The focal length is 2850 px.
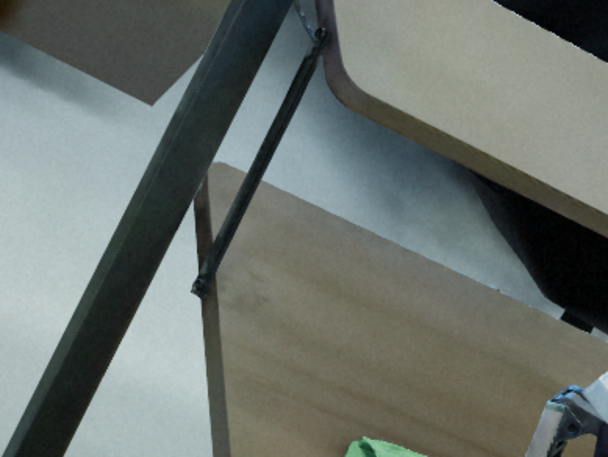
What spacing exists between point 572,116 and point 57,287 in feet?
3.334

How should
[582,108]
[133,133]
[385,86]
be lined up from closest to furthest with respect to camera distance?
[385,86] < [582,108] < [133,133]

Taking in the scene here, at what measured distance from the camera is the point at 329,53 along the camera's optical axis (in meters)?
1.621

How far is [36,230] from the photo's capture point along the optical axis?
2.697 metres

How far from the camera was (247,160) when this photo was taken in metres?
2.979

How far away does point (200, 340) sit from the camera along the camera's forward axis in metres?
2.758

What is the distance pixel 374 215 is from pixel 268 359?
145.8 cm

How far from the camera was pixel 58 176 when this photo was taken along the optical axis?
108.85 inches

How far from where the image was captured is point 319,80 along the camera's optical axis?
3152 mm

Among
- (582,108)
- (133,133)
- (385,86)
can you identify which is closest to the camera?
(385,86)

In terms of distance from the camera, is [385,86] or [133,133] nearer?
[385,86]

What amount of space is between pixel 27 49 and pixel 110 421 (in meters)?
0.440

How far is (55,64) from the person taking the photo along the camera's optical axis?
2.864 metres

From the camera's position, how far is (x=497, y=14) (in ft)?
5.763

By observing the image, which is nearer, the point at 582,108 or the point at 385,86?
the point at 385,86

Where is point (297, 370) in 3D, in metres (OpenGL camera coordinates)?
(-0.004, -0.081, -1.629)

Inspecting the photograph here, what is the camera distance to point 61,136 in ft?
9.196

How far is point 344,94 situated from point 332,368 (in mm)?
162

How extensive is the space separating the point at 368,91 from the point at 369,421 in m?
0.192

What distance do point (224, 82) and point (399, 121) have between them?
4.43 inches

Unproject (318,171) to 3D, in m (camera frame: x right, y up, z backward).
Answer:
(0.015, 0.061, -3.049)

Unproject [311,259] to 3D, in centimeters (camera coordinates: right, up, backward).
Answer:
(0.5, -1.8, -170.2)
